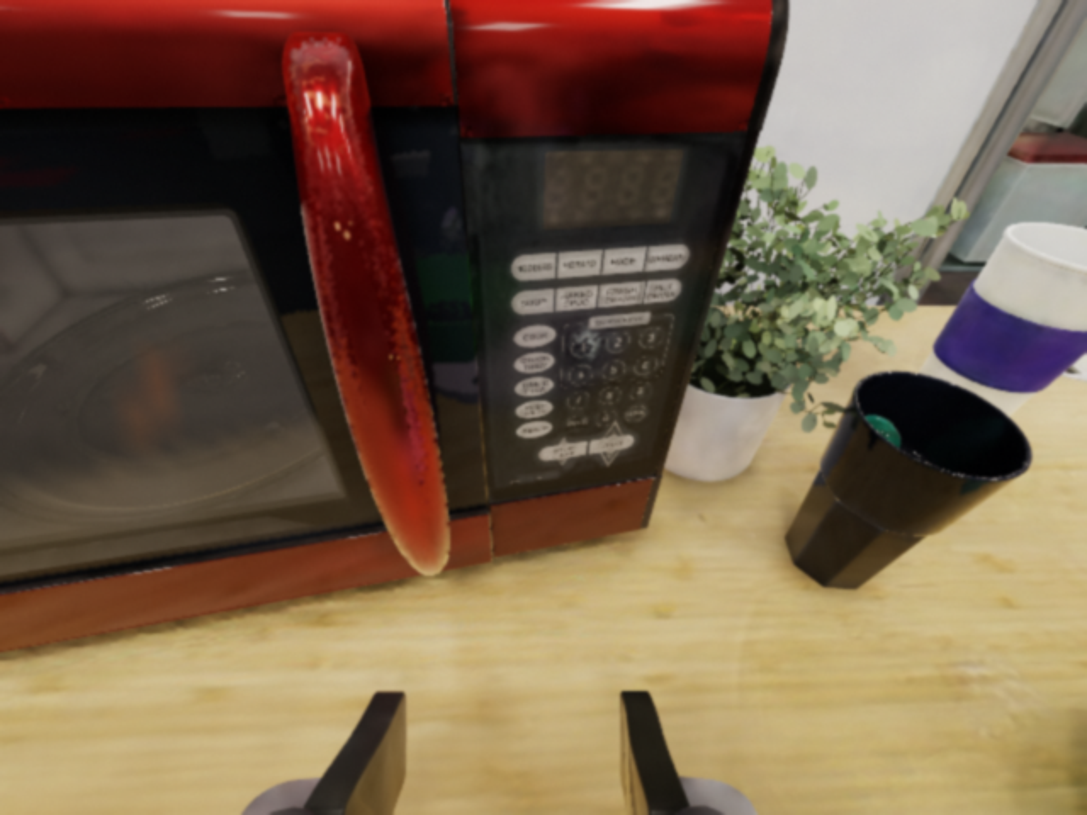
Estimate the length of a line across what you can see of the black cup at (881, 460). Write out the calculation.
Real size: about 7.6 cm
Endpoints: (844, 409), (934, 534)
Apparent size = sqrt((934 - 844)^2 + (534 - 409)^2) = 154 px
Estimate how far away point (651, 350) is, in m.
0.21
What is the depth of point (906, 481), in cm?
22.6
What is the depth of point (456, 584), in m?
0.30
